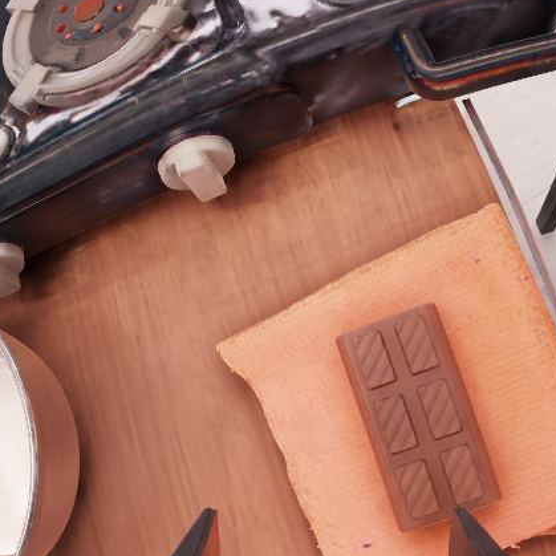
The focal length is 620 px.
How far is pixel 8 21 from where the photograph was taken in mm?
235

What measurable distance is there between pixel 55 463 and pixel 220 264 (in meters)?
0.092

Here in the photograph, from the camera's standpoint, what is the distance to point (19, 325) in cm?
24.4

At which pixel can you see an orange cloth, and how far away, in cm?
(337, 492), 18.7 cm

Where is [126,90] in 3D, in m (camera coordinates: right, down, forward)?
(-0.052, -0.066, 0.207)

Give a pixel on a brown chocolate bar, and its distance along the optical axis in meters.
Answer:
(386, 386), 0.181 meters

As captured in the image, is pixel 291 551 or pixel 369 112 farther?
pixel 369 112

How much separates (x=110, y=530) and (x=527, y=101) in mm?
971

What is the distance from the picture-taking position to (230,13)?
0.670 ft

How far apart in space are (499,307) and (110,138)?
138 mm

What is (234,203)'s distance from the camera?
0.232 meters

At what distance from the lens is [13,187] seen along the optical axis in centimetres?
20.8

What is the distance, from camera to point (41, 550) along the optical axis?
0.622 feet

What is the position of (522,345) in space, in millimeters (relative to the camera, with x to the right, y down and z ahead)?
(77, 19, 184)

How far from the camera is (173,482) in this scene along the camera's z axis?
0.211 m

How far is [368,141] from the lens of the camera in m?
0.225

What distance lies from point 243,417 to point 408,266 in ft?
0.251
